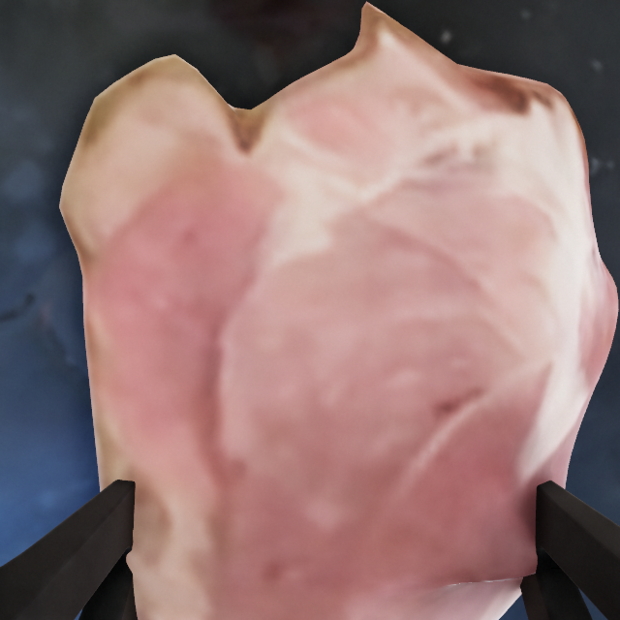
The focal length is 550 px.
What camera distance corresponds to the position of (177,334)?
0.322 feet

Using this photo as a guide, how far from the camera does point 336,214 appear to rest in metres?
0.10

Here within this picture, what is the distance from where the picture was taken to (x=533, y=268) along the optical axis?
92 millimetres

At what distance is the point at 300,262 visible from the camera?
3.77 inches

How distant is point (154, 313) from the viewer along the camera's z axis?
99mm

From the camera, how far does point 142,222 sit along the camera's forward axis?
0.324 ft

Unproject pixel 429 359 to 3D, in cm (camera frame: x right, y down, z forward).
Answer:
(2.0, 0.8, 9.1)

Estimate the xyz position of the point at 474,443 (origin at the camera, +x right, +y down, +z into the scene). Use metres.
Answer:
(0.027, 0.022, 0.091)

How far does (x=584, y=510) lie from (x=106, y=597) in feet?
0.26

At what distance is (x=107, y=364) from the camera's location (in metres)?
0.10

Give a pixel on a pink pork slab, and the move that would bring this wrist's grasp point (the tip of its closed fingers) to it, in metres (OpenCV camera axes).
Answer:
[274, 333], offset (-0.010, -0.032, -0.013)

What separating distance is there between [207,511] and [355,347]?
0.124 ft

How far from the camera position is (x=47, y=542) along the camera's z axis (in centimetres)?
7.6

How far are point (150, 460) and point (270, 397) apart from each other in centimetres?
2.4

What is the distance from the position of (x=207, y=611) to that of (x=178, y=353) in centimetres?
4.4
